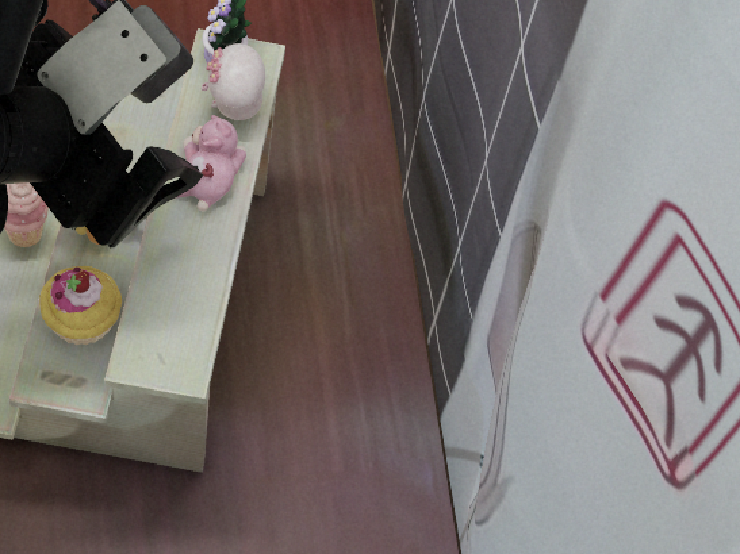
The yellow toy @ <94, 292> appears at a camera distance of 3.5 feet.
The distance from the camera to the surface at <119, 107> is 3.9 feet.
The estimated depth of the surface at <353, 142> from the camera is 4.4 feet.
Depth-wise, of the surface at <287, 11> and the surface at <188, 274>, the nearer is the surface at <188, 274>.
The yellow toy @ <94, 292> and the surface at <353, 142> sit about 1.1 feet from each other.
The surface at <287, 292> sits 4.2 feet from the camera.
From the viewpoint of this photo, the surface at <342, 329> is 4.1 feet away.
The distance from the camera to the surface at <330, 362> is 4.1 feet.
